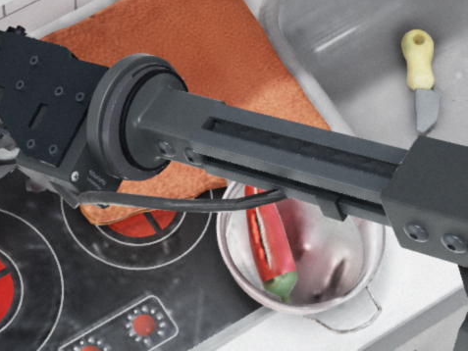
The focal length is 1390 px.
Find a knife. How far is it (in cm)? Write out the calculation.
Location: (428, 100)
Edge pixels: (407, 82), (433, 78)
Apparent span = sqrt((433 - 407)^2 + (82 - 78)^2) = 26 px
Physical span ≈ 1.7 cm
Distance from the camera = focal length * physical span / apparent span = 1390 * 1.7 / 26 = 90.9 cm
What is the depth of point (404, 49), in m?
0.93
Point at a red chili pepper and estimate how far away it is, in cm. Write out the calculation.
Location: (274, 282)
Edge pixels: (253, 260), (290, 249)
Apparent span = sqrt((290 - 253)^2 + (260 - 249)^2) = 39 px
Physical span ≈ 2.2 cm
Distance from the camera = focal length * physical span / apparent span = 1390 * 2.2 / 39 = 78.4 cm
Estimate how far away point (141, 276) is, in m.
0.81
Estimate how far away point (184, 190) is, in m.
0.82
